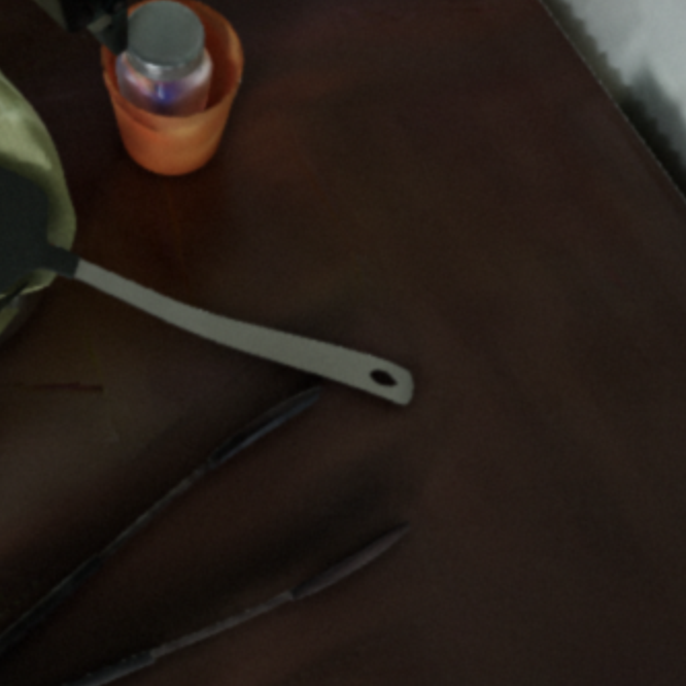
The distance from the camera to pixel (x=5, y=285) is 45 cm.
Pixel (x=5, y=285) lies at a distance from the utensil at (x=13, y=231) of about 3 cm.
The camera sees the utensil at (x=13, y=231) at a depth of 45 cm.
